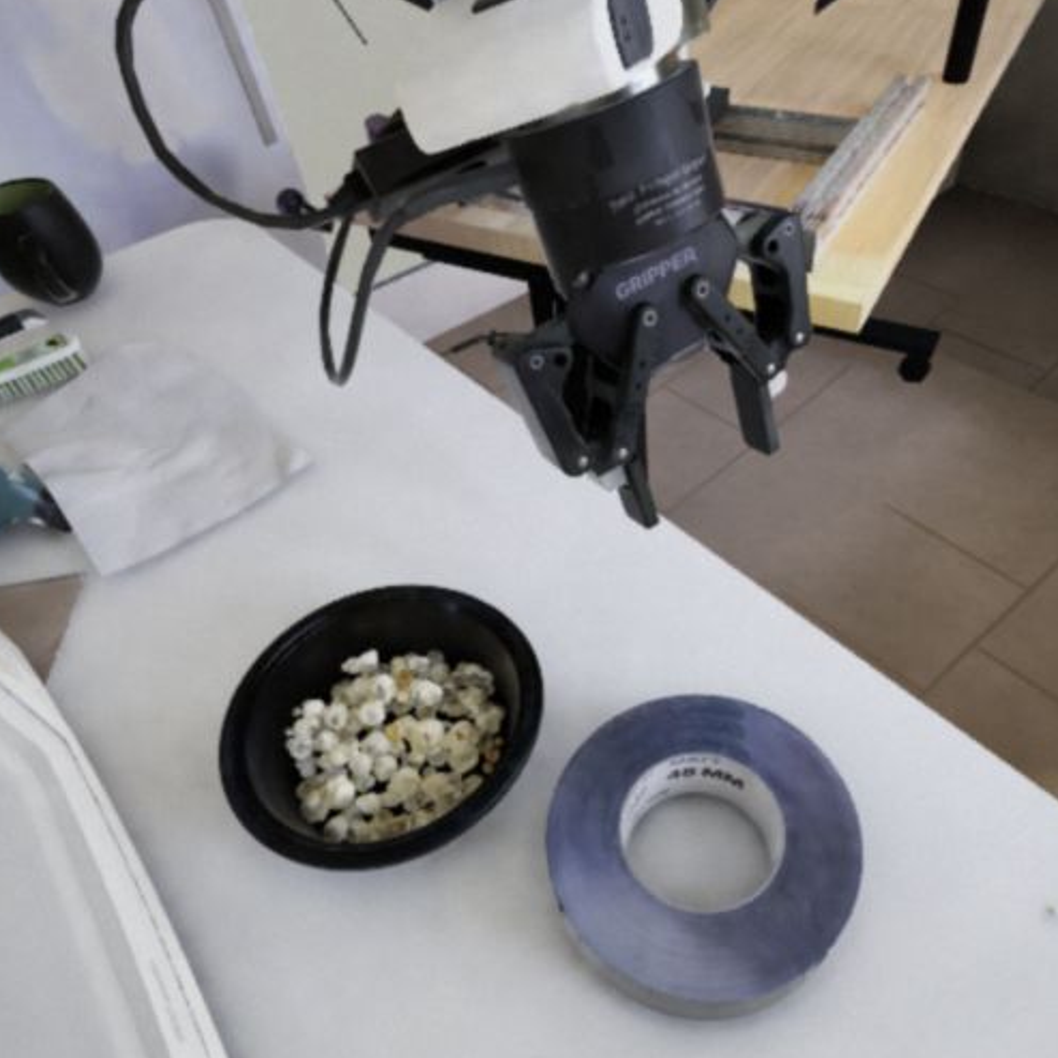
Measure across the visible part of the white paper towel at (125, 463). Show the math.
Actual size ≈ 18.3 cm
Edges: (60, 508), (233, 390)
Apparent size = sqrt((233 - 60)^2 + (508 - 390)^2) = 209 px
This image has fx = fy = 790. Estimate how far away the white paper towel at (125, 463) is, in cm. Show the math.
Distance from the camera = focal length * actual size / apparent size = 790 * 18.3 / 209 = 69.2 cm
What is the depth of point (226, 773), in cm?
42.2
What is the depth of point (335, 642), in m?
0.498
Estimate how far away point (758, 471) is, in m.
1.712
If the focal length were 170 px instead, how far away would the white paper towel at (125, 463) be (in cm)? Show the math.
Distance from the camera = focal length * actual size / apparent size = 170 * 18.3 / 209 = 14.9 cm
